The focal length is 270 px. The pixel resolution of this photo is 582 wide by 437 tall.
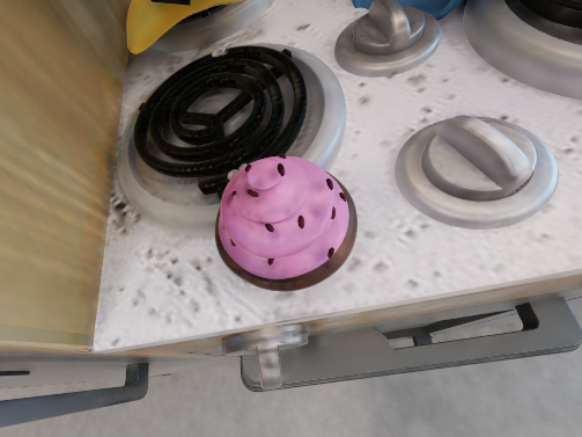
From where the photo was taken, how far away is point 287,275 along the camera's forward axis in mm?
85

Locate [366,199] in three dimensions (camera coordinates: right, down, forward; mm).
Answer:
(29, -7, 132)

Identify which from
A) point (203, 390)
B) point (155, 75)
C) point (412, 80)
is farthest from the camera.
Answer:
point (203, 390)

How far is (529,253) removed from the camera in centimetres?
11.6

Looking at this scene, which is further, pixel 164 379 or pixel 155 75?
pixel 164 379

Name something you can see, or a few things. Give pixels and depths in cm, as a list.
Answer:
- stove knob (471, 167): 12.1 cm
- pink cupcake (266, 245): 7.8 cm

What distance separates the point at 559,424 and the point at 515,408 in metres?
0.061

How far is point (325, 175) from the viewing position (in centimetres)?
8.7

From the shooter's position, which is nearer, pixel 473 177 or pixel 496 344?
pixel 473 177

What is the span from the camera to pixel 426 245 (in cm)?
12.0

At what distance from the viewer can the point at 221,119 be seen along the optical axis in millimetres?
150

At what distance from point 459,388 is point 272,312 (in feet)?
2.191

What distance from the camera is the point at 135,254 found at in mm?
128

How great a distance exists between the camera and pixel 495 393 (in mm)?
600

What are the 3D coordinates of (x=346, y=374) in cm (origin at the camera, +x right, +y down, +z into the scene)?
(3.6, 12.1, 21.2)

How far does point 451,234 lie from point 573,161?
0.054 meters

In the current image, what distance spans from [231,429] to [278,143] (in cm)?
69.9

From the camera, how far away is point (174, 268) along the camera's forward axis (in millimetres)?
123
